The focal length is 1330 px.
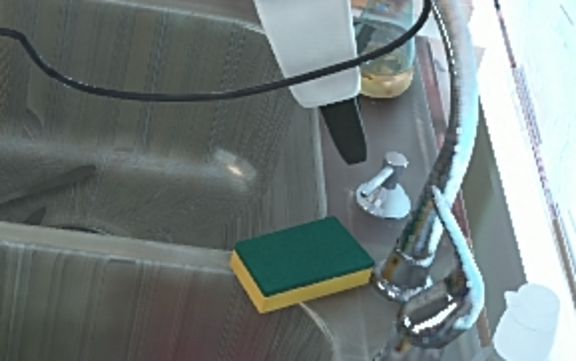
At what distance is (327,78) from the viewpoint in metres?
0.726

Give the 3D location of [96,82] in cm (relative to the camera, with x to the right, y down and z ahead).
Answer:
(-19.9, -10.2, 139.8)

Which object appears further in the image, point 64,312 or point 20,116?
point 20,116

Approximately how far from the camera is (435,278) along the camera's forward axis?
1.101 metres

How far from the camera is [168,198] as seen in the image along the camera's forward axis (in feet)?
4.641

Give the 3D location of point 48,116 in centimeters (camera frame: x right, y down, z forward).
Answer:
(-25.2, -6.8, 141.9)

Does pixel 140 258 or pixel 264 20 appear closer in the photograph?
pixel 264 20

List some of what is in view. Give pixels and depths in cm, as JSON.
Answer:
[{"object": "faucet handle", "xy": [459, 296], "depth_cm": 94.2}, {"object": "faucet spout", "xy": [417, 240], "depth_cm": 104.1}, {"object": "silver utensil", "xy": [72, 174], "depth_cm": 140.0}]

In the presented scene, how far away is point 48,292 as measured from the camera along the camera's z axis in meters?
1.055

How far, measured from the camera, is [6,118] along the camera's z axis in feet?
4.646

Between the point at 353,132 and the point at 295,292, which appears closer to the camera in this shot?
the point at 353,132

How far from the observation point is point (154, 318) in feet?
3.528

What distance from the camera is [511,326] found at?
0.699 m

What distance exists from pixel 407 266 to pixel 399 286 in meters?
0.020

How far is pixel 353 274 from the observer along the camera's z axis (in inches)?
41.67

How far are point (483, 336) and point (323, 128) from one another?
0.909ft

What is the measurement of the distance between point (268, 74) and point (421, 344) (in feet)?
1.623

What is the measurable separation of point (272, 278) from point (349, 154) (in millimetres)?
203
